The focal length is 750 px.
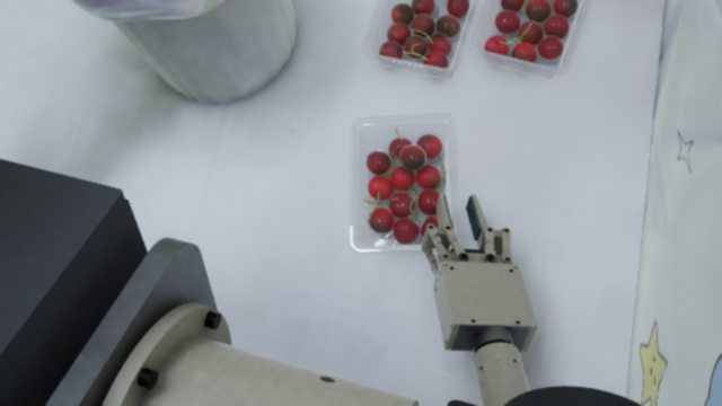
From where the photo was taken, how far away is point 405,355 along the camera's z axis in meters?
0.854

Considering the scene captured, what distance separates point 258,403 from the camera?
0.385 meters

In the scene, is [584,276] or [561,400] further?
[584,276]

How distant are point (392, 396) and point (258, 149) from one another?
23.95 inches

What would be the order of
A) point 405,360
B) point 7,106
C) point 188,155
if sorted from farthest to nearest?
1. point 7,106
2. point 188,155
3. point 405,360

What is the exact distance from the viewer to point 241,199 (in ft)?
3.120

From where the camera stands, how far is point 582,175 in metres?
0.897

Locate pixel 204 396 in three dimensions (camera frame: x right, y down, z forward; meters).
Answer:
(-0.080, 0.099, 0.388)

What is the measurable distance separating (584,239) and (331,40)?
1.382 ft

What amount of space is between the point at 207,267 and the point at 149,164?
0.555 feet

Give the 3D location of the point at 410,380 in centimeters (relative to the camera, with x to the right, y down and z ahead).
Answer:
(5.5, 19.9, 84.4)

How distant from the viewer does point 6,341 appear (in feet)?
1.175

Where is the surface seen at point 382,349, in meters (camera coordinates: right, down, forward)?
(0.025, 0.166, 0.860)

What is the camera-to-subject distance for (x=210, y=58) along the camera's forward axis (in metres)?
0.891

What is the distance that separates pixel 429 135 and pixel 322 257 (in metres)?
0.196

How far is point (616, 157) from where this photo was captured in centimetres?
89.8

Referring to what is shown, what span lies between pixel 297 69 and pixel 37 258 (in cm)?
65.3

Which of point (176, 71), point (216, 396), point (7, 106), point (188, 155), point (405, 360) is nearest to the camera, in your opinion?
point (216, 396)

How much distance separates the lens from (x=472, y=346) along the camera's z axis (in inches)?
28.24

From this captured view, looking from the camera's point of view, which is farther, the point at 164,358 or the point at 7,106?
the point at 7,106

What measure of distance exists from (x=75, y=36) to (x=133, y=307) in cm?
80.0

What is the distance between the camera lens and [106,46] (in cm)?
106.3

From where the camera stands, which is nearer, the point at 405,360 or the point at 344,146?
the point at 405,360
